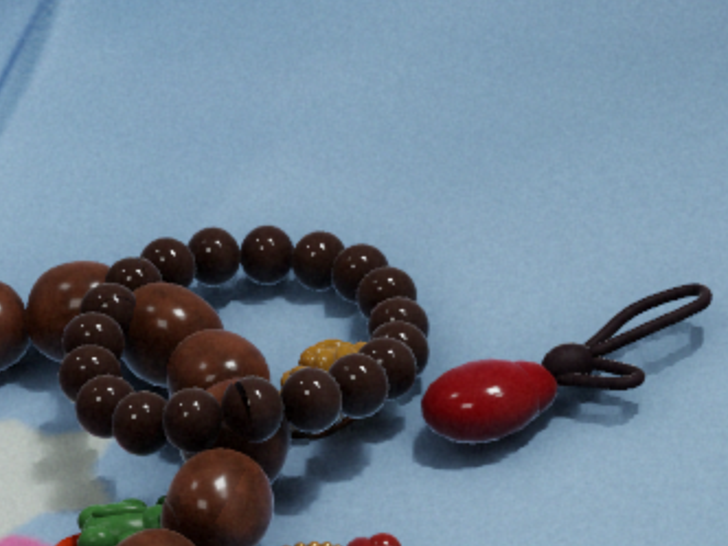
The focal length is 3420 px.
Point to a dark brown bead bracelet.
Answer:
[336,264]

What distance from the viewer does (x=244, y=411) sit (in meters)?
0.52

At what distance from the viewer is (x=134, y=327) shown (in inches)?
21.88

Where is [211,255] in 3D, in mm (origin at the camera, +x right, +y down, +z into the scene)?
(-26, -3, 575)

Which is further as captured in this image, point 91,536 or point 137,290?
point 137,290

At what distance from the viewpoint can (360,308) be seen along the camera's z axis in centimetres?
56.4

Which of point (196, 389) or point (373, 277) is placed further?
point (373, 277)

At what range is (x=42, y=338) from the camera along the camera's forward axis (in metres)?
0.57

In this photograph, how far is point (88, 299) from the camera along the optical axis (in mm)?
556

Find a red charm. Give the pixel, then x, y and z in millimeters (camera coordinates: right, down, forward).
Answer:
(476, 417), at (17, 22, 527)

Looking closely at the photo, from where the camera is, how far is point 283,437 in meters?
0.53

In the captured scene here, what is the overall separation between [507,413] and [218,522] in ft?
0.17

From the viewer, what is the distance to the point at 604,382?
53.2 centimetres

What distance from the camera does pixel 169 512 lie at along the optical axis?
1.676 feet

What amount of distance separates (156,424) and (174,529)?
2.2cm

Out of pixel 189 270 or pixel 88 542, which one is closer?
pixel 88 542

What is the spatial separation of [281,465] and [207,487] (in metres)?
0.02

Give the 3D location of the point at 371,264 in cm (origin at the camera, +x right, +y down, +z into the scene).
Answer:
(0.1, -0.1, 56.9)
